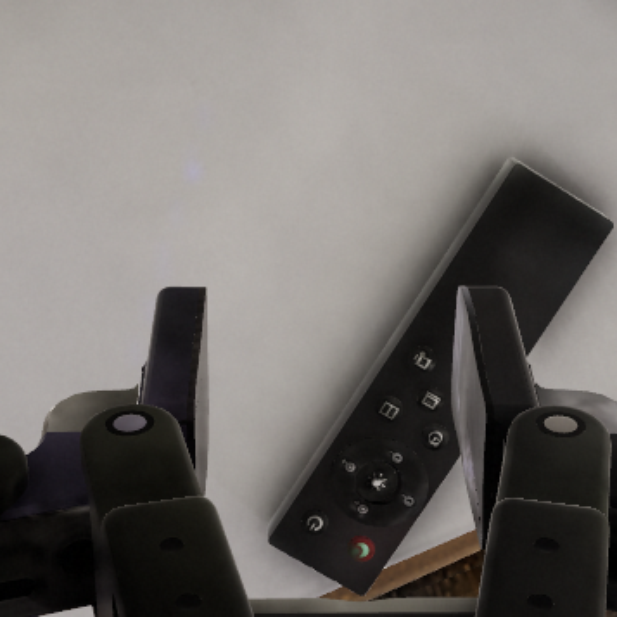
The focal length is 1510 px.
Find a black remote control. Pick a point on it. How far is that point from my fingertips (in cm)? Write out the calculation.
Where the fingertips would meet: pixel (329, 343), depth ≈ 22.7 cm
Black remote control: pixel (413, 431), depth ≈ 49.6 cm
Ahead = object depth - fingertip depth = 49.6 - 22.7 = 26.9 cm
Right of the fingertips ≈ 3.8 cm
Down from the fingertips ≈ 4.7 cm
Straight-line distance = sqrt(ahead^2 + right^2 + down^2) = sqrt(26.9^2 + 3.8^2 + 4.7^2) = 27.6 cm
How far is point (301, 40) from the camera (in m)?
0.48
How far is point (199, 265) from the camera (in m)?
0.50
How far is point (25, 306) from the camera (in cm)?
50.0
